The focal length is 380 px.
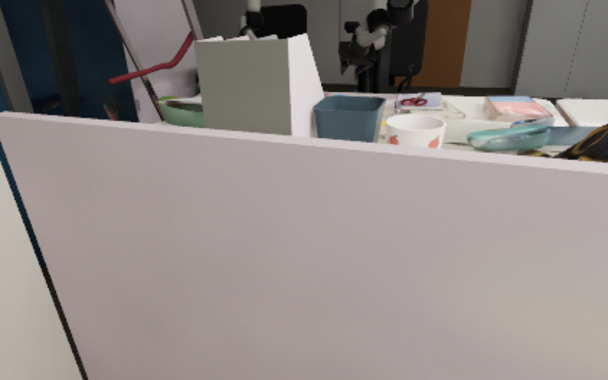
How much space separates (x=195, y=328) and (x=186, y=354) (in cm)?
9.9

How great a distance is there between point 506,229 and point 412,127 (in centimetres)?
45.2

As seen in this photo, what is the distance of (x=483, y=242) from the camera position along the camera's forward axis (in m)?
0.481

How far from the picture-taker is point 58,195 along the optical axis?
746mm

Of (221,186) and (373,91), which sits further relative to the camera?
(373,91)

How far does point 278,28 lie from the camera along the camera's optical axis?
9.266ft

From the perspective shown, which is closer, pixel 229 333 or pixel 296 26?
pixel 229 333

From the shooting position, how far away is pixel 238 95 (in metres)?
0.776

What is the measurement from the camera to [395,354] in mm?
610

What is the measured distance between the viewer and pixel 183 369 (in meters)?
0.855

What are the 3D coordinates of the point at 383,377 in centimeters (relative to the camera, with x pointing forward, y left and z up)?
(64.0, -12.2, -29.7)

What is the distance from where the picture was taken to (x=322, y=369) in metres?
0.685

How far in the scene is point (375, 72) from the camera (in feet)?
5.266

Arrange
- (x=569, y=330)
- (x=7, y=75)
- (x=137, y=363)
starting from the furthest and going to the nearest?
(x=7, y=75) > (x=137, y=363) > (x=569, y=330)

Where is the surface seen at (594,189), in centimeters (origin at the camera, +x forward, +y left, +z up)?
(41.7, -28.7, 0.2)

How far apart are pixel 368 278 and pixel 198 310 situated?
36.5cm

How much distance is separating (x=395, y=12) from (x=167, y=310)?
0.878m
